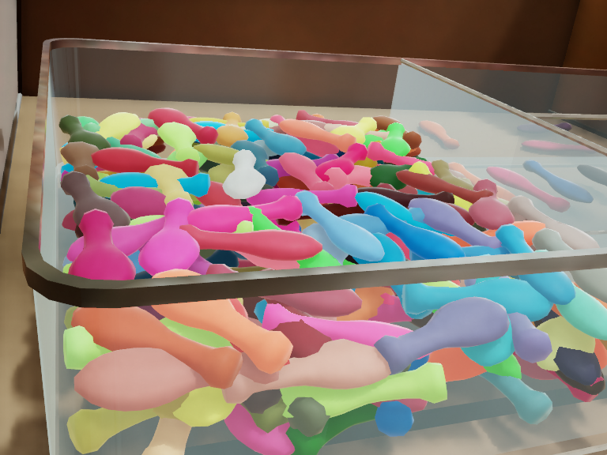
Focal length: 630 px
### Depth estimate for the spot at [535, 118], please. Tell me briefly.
Estimated at 20.7 cm.

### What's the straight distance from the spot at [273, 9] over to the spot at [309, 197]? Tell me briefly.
Around 23.0 cm.

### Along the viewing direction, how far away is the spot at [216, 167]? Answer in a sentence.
It's 21.9 cm away.

